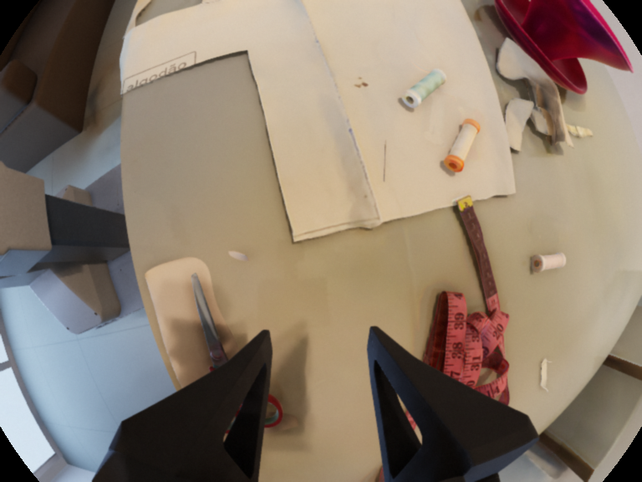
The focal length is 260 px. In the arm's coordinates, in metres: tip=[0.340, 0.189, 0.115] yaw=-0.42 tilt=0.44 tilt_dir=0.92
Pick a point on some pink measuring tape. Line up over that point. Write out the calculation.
Pink measuring tape: at (474, 348)
Where the gripper would land: (307, 303)
Offset right in the picture ≈ 0.136 m
Offset up in the picture ≈ -0.044 m
Picture right, in the arm's axes = (cos(yaw), sin(yaw)) = (cos(-0.42), sin(-0.42)) = (0.913, -0.408)
Picture up, in the arm's axes = (-sin(yaw), cos(yaw)) = (0.408, 0.913)
Move = offset right · picture right + offset up · picture up = 0.136 · (0.913, -0.408) + (-0.044) · (0.408, 0.913) = (0.106, -0.096) m
Goal = tip + move = (0.340, 0.189) + (0.106, -0.096) = (0.446, 0.093) m
Distance to move = √(0.106² + (-0.096)²) = 0.143 m
Lined up already (within 0.02 m)? 0.143 ≥ 0.02, so no
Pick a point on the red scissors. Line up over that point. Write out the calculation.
Red scissors: at (211, 337)
Where the gripper would land: (307, 303)
Offset right in the picture ≈ -0.071 m
Offset up in the picture ≈ -0.024 m
Picture right, in the arm's axes = (cos(yaw), sin(yaw)) = (cos(-0.42), sin(-0.42)) = (0.913, -0.408)
Picture up, in the arm's axes = (-sin(yaw), cos(yaw)) = (0.408, 0.913)
Move = offset right · picture right + offset up · picture up = -0.071 · (0.913, -0.408) + (-0.024) · (0.408, 0.913) = (-0.075, 0.007) m
Goal = tip + move = (0.340, 0.189) + (-0.075, 0.007) = (0.265, 0.196) m
Distance to move = √((-0.075)² + 0.007²) = 0.075 m
Lined up already (within 0.02 m)? 0.075 ≥ 0.02, so no
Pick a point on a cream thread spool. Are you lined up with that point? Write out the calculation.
Cream thread spool: at (471, 127)
Where the gripper would land: (307, 303)
Offset right in the picture ≈ 0.151 m
Offset up in the picture ≈ 0.152 m
Picture right, in the arm's axes = (cos(yaw), sin(yaw)) = (cos(-0.42), sin(-0.42)) = (0.913, -0.408)
Picture up, in the arm's axes = (-sin(yaw), cos(yaw)) = (0.408, 0.913)
Move = offset right · picture right + offset up · picture up = 0.151 · (0.913, -0.408) + 0.152 · (0.408, 0.913) = (0.200, 0.077) m
Goal = tip + move = (0.340, 0.189) + (0.200, 0.077) = (0.540, 0.266) m
Distance to move = √(0.200² + 0.077²) = 0.214 m
Lined up (within 0.02 m)? 0.214 ≥ 0.02, so no
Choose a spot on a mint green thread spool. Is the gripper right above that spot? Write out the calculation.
Mint green thread spool: at (432, 79)
Where the gripper would land: (307, 303)
Offset right in the picture ≈ 0.115 m
Offset up in the picture ≈ 0.197 m
Picture right, in the arm's axes = (cos(yaw), sin(yaw)) = (cos(-0.42), sin(-0.42)) = (0.913, -0.408)
Picture up, in the arm's axes = (-sin(yaw), cos(yaw)) = (0.408, 0.913)
Move = offset right · picture right + offset up · picture up = 0.115 · (0.913, -0.408) + 0.197 · (0.408, 0.913) = (0.185, 0.133) m
Goal = tip + move = (0.340, 0.189) + (0.185, 0.133) = (0.525, 0.322) m
Distance to move = √(0.185² + 0.133²) = 0.228 m
Lined up (within 0.02 m)? 0.228 ≥ 0.02, so no
